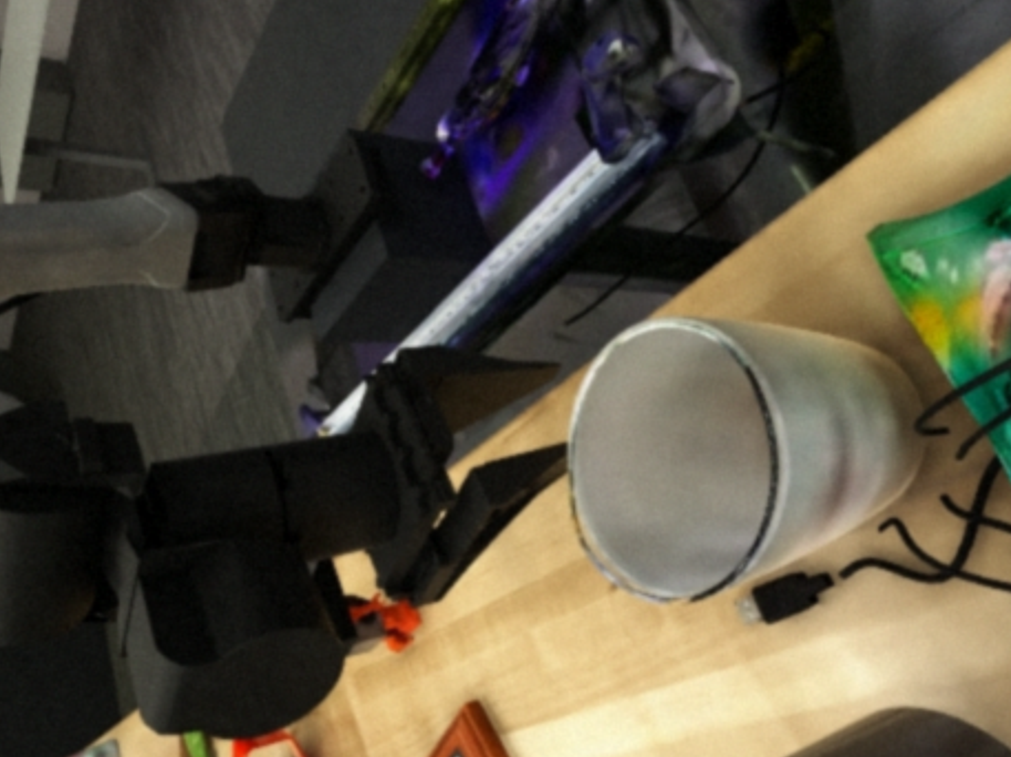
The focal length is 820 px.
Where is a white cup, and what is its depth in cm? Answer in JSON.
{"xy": [682, 434], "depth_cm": 35.7}
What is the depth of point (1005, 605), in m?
0.31
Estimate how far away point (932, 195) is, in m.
0.33
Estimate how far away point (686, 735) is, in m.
0.42
